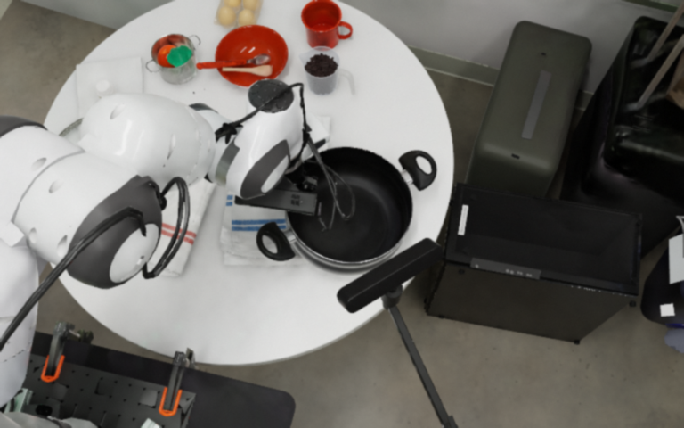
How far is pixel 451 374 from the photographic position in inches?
79.71

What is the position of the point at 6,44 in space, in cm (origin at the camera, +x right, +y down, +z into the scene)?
(-119.0, -60.2, 251.8)

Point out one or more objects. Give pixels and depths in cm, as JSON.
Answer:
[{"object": "measuring cup", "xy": [322, 86], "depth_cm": 153.3}, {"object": "red handled spoon", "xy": [263, 57], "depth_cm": 161.5}, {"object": "green toy vegetable", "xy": [175, 56], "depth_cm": 154.0}, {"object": "red mug", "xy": [322, 28], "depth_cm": 164.9}]

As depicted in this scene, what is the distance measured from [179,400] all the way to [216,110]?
66.4 centimetres

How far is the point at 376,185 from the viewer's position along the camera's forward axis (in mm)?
1459

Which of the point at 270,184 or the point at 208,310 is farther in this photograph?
the point at 208,310

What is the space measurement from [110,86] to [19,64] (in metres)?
1.176

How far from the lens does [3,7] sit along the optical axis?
258.3 centimetres

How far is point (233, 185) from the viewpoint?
41.29 inches

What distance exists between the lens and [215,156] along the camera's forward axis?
104.3 centimetres

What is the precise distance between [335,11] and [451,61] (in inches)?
33.90

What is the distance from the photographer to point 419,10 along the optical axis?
7.196 ft

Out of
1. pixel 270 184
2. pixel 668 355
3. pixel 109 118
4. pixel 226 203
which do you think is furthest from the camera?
pixel 668 355

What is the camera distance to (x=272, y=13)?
167.1 cm

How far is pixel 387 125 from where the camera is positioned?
154.8 centimetres

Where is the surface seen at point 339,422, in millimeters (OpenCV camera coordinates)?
(-6, 580, 1979)

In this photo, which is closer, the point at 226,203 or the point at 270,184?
the point at 270,184

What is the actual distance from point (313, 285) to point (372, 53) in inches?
22.24
